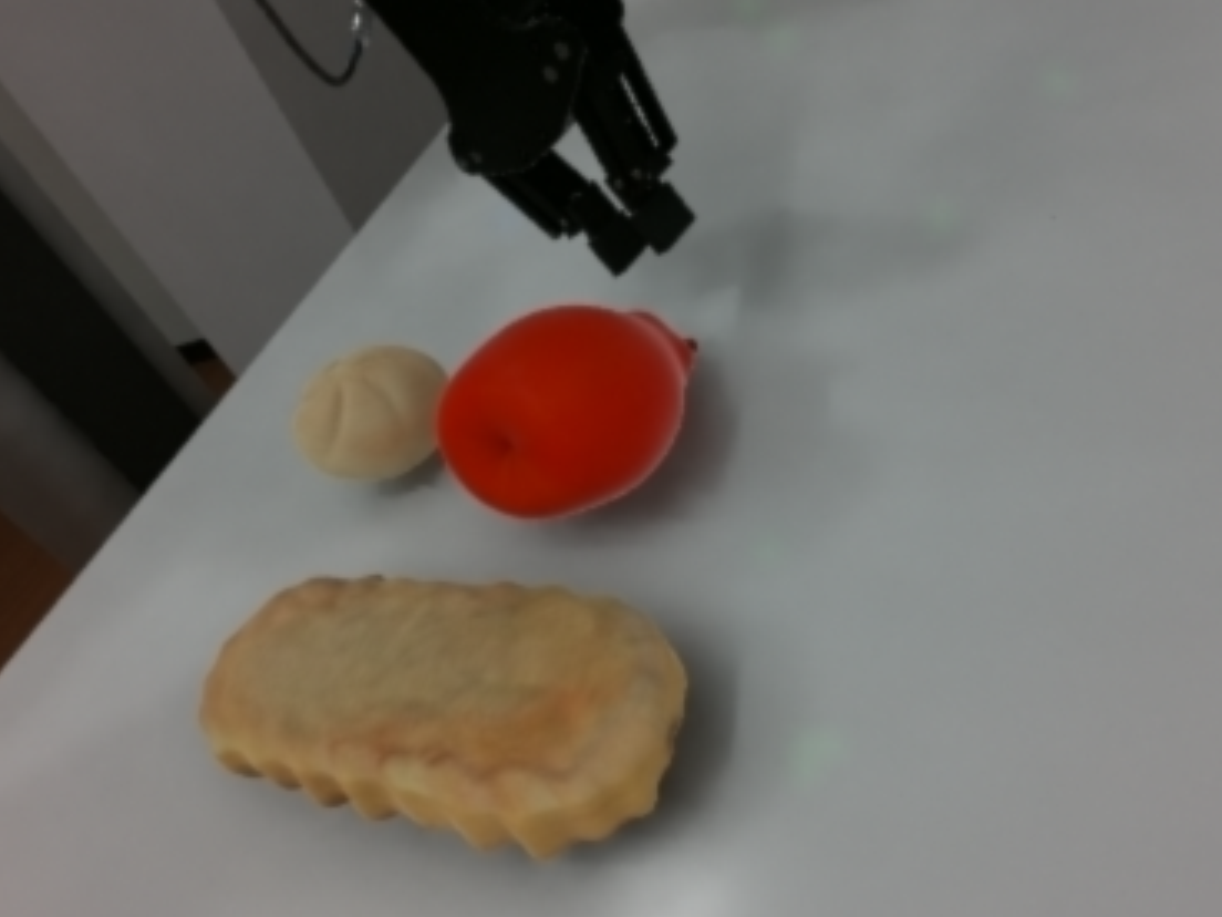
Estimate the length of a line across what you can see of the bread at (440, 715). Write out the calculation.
Physical span ≈ 6.2 cm
Edges: (422, 826), (462, 584)
Span in pixels = √((462 - 422)² + (826 - 584)²) = 245 px
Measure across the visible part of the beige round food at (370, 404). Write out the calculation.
Physical span ≈ 5.3 cm
Edges: (354, 481), (383, 346)
Span in pixels = √((383 - 354)² + (481 - 346)²) = 138 px
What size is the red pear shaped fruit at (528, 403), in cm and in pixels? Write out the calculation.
Physical span ≈ 7.2 cm
Edges: (445, 385), (676, 435)
Span in pixels = √((676 - 445)² + (435 - 385)²) = 236 px
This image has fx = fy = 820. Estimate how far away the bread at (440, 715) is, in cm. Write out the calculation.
Depth = focal length · physical span / span in pixels = 820 · 6.2 / 245 = 20.8 cm
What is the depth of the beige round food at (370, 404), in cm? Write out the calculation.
Depth = focal length · physical span / span in pixels = 820 · 5.3 / 138 = 31.5 cm
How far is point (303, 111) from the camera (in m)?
1.430
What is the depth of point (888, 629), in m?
0.197
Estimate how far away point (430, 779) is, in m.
0.182
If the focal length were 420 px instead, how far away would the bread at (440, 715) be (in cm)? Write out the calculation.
Depth = focal length · physical span / span in pixels = 420 · 6.2 / 245 = 10.6 cm
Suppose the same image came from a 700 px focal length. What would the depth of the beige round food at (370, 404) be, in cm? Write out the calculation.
Depth = focal length · physical span / span in pixels = 700 · 5.3 / 138 = 26.9 cm
